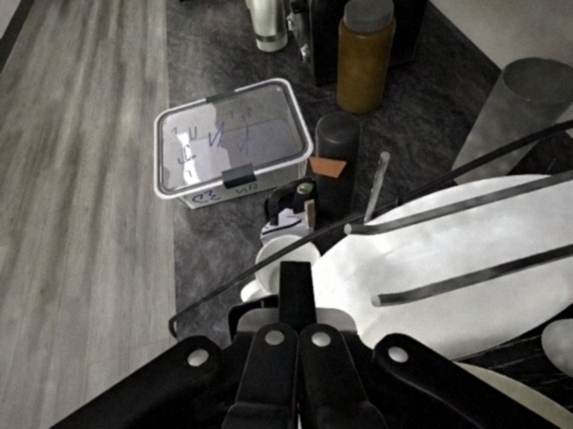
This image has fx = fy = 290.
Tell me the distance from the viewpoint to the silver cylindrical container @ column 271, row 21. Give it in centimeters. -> around 69.7 cm
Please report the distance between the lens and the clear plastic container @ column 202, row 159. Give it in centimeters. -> around 49.8 cm
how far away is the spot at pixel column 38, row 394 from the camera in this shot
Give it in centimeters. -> around 123.3 cm
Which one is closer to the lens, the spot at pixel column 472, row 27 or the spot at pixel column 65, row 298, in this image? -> the spot at pixel column 472, row 27
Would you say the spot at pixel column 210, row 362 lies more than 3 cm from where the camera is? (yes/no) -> yes
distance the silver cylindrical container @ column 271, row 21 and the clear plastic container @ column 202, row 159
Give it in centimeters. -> around 43.1 cm
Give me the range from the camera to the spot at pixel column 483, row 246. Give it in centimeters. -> around 15.4 cm
